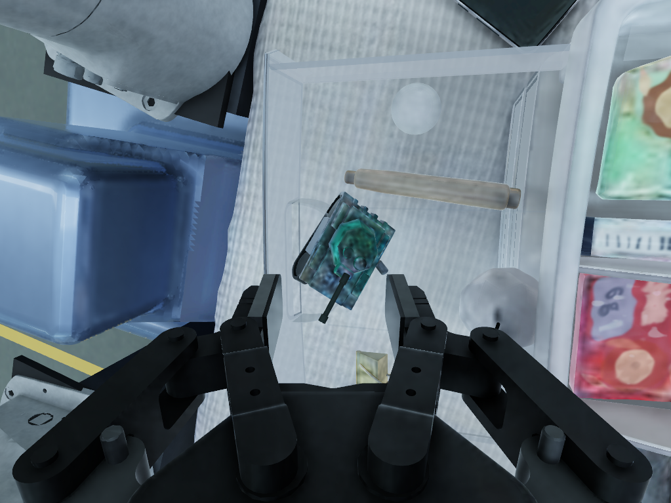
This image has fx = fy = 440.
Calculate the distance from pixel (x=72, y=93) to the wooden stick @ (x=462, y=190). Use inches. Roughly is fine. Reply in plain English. Around 36 inches, point to point.
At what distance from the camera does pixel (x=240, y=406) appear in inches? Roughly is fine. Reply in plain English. Roughly 4 inches from the viewpoint.
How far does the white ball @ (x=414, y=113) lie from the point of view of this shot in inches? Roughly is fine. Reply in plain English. It's roughly 8 inches from the lens.
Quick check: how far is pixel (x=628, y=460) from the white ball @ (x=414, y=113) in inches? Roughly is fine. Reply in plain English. About 6 inches apart.
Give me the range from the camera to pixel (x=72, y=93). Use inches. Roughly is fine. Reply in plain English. It's roughly 34 inches from the lens.
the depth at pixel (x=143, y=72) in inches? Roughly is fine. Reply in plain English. Looks like 13 inches.
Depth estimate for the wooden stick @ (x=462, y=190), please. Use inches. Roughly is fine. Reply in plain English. Approximately 9 inches.
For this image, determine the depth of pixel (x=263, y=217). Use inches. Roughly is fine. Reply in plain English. It's about 8 inches away.
